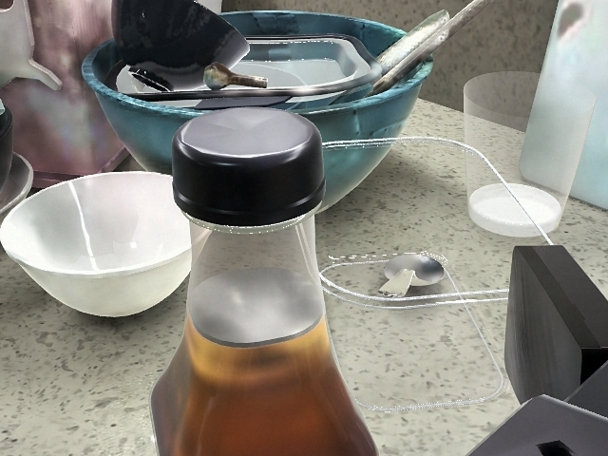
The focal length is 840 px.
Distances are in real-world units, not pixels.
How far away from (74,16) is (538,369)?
1.895 ft

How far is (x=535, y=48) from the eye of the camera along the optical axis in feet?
2.430

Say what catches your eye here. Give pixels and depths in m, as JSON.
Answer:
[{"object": "peeler", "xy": [16, 33], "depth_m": 0.628}, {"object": "white bowl", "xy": [128, 242], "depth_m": 0.566}]

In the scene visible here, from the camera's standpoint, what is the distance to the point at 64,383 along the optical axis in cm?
46.7

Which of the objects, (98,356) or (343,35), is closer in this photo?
(98,356)

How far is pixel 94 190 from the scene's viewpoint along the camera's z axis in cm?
56.3

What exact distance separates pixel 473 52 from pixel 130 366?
0.473m

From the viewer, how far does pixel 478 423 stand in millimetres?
435

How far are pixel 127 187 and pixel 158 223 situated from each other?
0.032 m

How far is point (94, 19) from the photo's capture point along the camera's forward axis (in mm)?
657

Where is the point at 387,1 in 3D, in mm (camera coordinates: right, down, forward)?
(84, -230, 850)

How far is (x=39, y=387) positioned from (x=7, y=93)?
0.293 metres

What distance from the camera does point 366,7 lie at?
2.867 ft

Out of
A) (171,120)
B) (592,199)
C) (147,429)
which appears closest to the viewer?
(147,429)

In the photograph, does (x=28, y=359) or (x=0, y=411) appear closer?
(x=0, y=411)

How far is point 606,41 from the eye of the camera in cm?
62.1

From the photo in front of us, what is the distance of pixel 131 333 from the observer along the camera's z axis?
50.7 cm

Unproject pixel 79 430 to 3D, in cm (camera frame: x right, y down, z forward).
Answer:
(-11.6, 10.4, 43.4)
